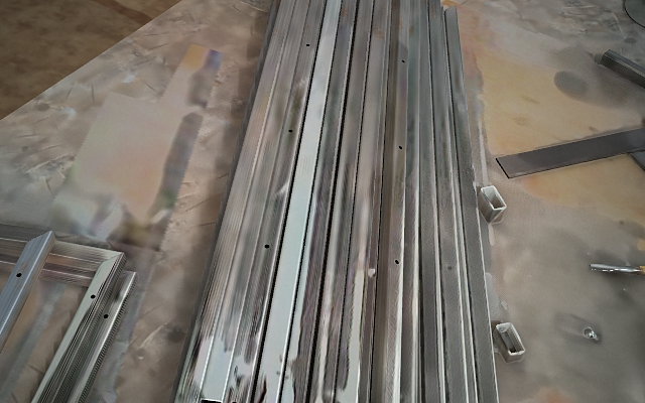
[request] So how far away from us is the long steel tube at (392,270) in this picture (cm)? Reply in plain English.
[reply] It's about 52.1cm away.
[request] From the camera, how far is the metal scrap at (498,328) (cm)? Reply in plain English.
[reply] 54.9cm, roughly.
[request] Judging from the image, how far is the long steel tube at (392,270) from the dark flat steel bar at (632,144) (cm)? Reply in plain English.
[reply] The distance is about 35.7cm.
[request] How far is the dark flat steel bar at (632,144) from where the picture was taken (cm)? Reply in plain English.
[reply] Approximately 71.8cm.
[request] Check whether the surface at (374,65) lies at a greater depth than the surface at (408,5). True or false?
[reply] False
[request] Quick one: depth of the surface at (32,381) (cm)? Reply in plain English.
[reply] Its depth is about 51.3cm.
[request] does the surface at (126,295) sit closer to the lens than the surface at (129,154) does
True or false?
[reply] True
